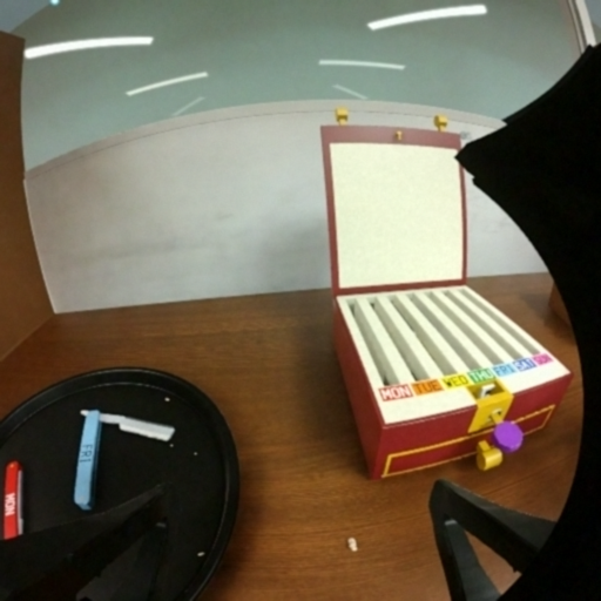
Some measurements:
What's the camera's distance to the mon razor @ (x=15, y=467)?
about 17.9 centimeters
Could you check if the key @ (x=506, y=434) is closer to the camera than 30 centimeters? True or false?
true
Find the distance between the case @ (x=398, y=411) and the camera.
about 19.9 centimeters
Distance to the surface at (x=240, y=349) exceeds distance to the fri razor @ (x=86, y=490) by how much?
about 24.6 centimeters
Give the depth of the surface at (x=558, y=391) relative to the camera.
about 19.8 centimeters
